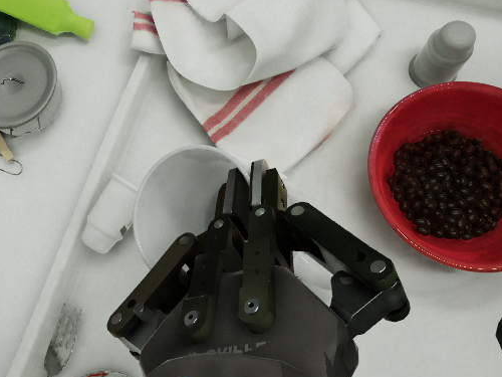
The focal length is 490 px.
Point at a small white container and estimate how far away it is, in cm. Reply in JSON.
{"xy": [113, 228], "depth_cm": 45.3}
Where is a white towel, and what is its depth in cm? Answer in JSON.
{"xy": [235, 33], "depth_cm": 48.1}
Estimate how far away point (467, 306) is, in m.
0.423
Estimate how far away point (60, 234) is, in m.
0.500
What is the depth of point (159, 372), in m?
0.158
